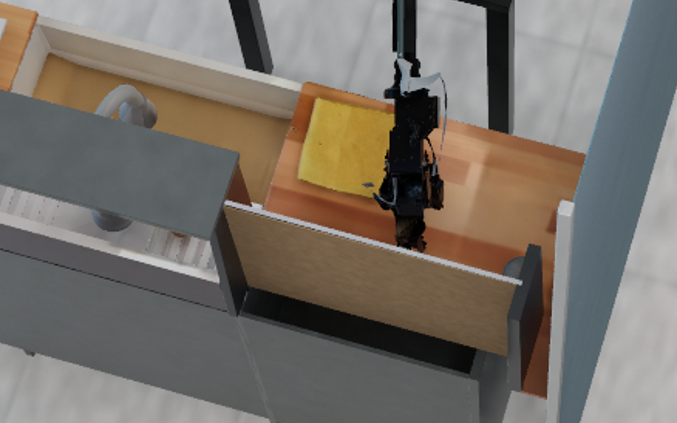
Input: In this picture, how far from the camera is point column 297, row 261, in feet?
Output: 8.9 feet
Input: In this picture, how far from the camera is point column 611, row 215, in feet?
Output: 8.9 feet
Input: In this picture, how far from the camera is point column 418, row 317, in feet?
Output: 9.1 feet
Input: In this picture, how far from the camera is point column 280, row 357, in feet?
Output: 9.7 feet
Input: In this picture, how far from the camera is point column 209, row 286, in feet?
Output: 9.1 feet
Input: In this picture, how far from the camera is point column 367, row 403, in feet?
Output: 10.0 feet
